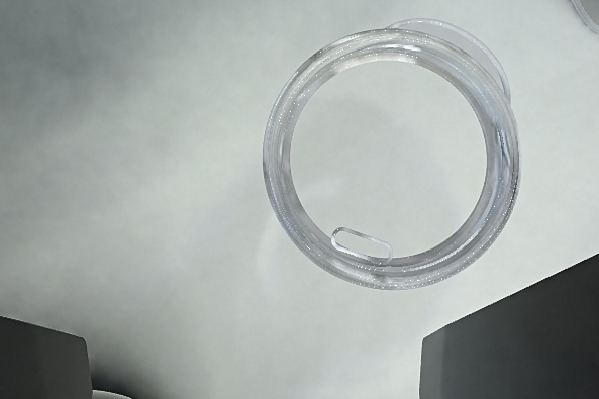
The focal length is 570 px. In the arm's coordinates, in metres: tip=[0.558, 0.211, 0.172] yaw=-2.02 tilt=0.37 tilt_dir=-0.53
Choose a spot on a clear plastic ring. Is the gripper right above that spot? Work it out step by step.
Clear plastic ring: at (429, 147)
Where the gripper would land: (278, 267)
Error right in the picture: about 0.049 m
Error up in the picture: about 0.039 m
Picture right, in the arm's axes = (cos(yaw), sin(yaw)) = (cos(-2.02), sin(-2.02)) = (-0.434, -0.901)
Picture up, in the arm's axes = (-sin(yaw), cos(yaw)) = (0.901, -0.434)
Move = error right * picture right + error up * picture up = 0.049 * (-0.434, -0.901) + 0.039 * (0.901, -0.434) = (0.014, -0.061) m
Goal = tip + move = (0.558, 0.211) + (0.014, -0.061) = (0.572, 0.150) m
Distance to move = sqrt(0.014^2 + (-0.061)^2) = 0.063 m
Lined up (within 0.02 m)? 0.063 >= 0.02, so no
